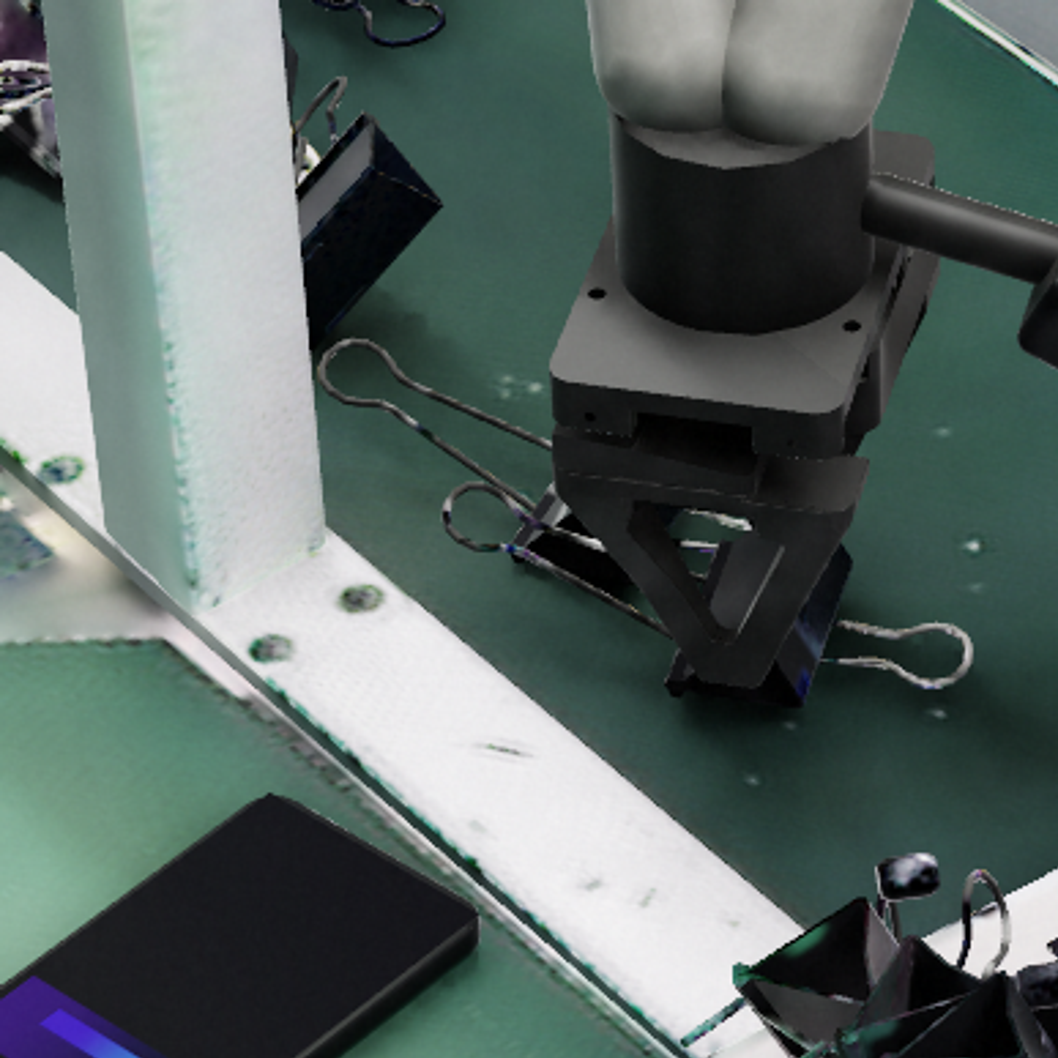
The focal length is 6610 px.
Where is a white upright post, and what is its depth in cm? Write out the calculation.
Location: (176, 392)
Opposite edges: (79, 312), (303, 287)
Size in pixels = sqrt((303 - 79)**2 + (312 - 287)**2) = 225 px
Actual size ~ 5.4 cm
Distance = focal length * actual size / size in pixels = 6610 * 5.4 / 225 = 158.6 cm
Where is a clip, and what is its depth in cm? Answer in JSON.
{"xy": [370, 220], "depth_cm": 159.2}
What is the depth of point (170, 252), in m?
1.47
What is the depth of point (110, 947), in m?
1.45
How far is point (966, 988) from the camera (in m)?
1.34
